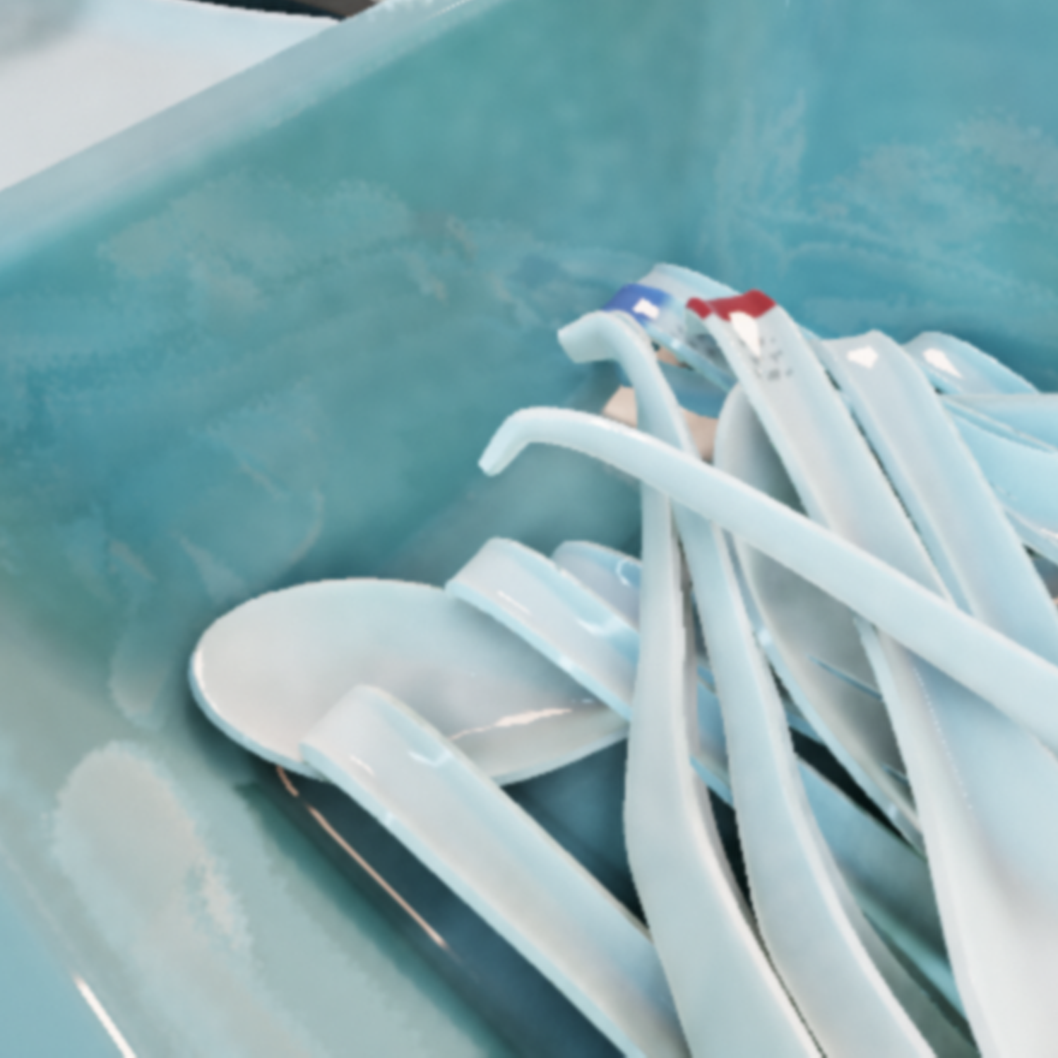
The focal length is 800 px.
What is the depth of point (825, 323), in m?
0.194
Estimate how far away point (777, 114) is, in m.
0.179
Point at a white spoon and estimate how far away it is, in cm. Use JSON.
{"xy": [828, 984], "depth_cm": 8.8}
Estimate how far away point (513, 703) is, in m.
0.141
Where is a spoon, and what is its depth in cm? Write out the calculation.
Location: (366, 736)
Edges: (480, 915), (552, 837)
Span in pixels = sqrt((552 - 480)^2 + (915 - 837)^2) = 106 px
Real span ≈ 1.4 cm
Depth = focal length * real span / span in pixels = 800 * 1.4 / 106 = 10.6 cm
